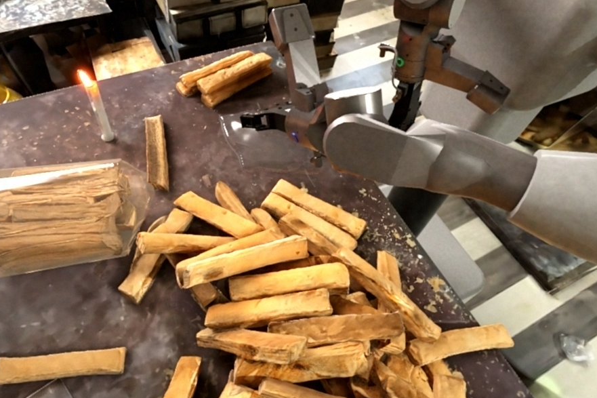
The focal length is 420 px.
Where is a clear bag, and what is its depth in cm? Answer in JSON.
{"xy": [57, 214], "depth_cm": 67.0}
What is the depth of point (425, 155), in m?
0.398
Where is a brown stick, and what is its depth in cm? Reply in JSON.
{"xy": [342, 327], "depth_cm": 56.3}
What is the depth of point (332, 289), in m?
0.606
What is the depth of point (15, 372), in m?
0.595
